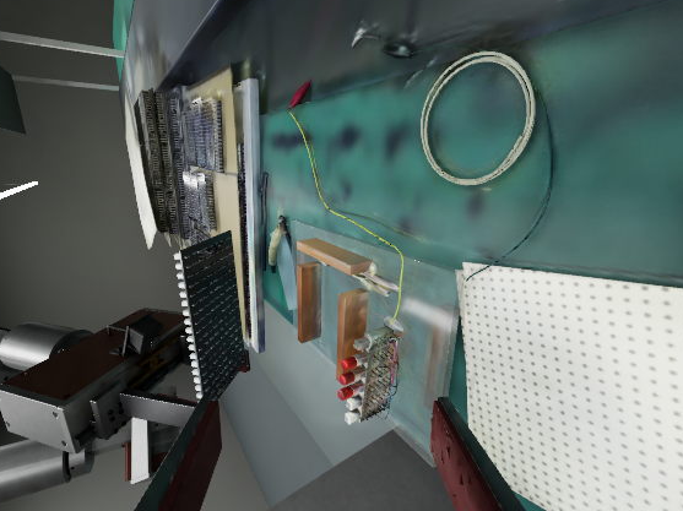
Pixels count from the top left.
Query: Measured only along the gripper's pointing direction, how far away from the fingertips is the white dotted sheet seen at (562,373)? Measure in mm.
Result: The white dotted sheet seen at (562,373) is 77 millimeters ahead.
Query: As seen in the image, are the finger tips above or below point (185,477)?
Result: The finger tips appear above point (185,477) in the image.
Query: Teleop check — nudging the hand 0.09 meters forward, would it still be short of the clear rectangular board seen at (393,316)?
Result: yes
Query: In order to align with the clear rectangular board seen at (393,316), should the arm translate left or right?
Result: For the clear rectangular board seen at (393,316), it's right.
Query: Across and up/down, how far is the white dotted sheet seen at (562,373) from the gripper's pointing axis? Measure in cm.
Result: To center the white dotted sheet seen at (562,373) on the tool axis, the gripper moves 15.5 centimeters right and 3.2 centimeters down.
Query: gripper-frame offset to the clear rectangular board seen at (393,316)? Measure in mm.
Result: The hand-frame displacement from the fingertips to the clear rectangular board seen at (393,316) is 70 millimeters right, 38 millimeters down and 173 millimeters forward.
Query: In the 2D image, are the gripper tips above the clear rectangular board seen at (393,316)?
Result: No.
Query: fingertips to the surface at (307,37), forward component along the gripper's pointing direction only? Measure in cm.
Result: About 35.4 centimeters, forward only.
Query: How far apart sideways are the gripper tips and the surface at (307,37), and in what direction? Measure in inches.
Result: 0.6 inches left, more or less.
